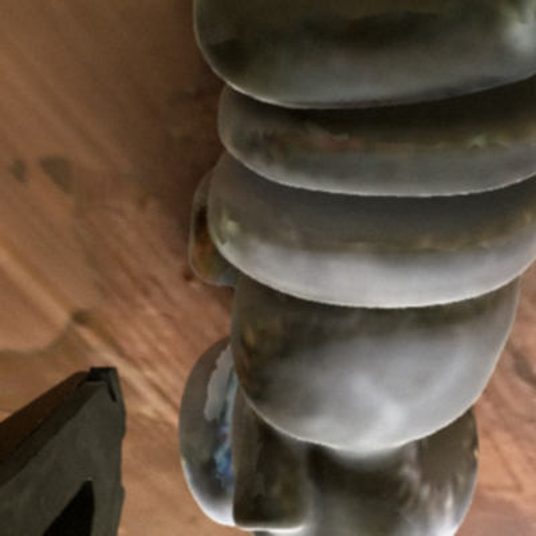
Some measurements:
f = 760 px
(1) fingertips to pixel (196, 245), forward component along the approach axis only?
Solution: 0.9 cm.
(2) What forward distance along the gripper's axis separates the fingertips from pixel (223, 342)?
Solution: 2.2 cm.
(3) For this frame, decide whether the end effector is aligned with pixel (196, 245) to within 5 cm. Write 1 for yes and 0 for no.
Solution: 1
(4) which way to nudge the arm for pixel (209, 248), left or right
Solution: Left.
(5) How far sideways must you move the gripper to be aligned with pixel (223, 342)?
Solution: Left 2.1 cm.
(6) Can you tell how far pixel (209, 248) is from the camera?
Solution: 9.7 cm.
